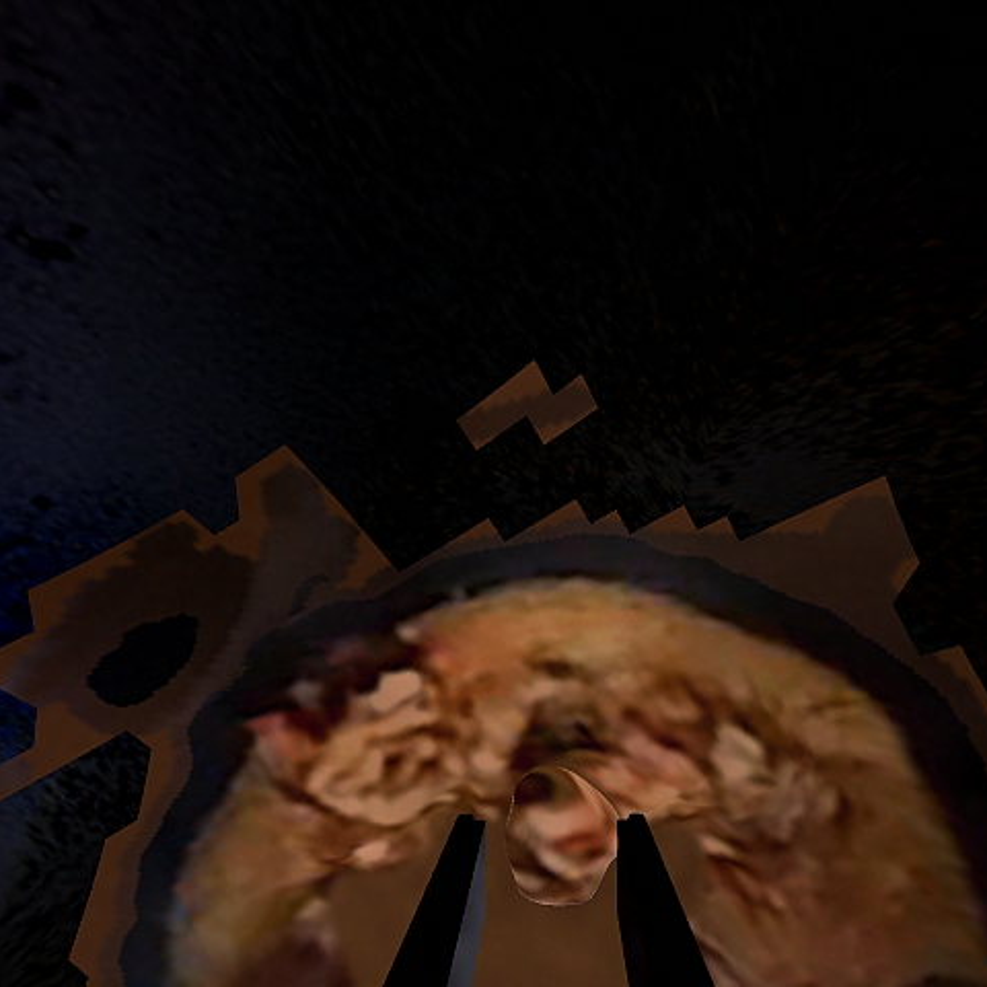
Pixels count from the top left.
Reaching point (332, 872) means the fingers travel 59 mm left, 10 mm down and 12 mm forward.
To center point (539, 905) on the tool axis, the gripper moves 3 mm left and 16 mm down.
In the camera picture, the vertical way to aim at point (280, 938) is down.
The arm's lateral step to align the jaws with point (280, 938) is 70 mm left.
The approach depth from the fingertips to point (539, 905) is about 8 mm.
